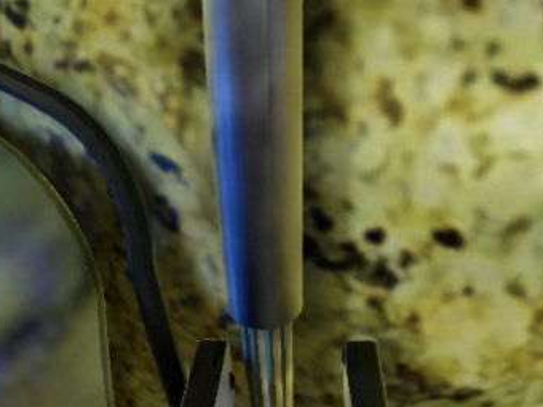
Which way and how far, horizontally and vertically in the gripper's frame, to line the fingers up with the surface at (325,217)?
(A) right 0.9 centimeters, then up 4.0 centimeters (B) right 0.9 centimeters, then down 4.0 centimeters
A
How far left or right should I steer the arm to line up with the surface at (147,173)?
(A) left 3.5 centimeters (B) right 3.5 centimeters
A
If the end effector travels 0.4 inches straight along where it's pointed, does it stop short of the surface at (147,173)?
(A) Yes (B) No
A
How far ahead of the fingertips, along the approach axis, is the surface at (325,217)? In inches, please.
0.3 inches
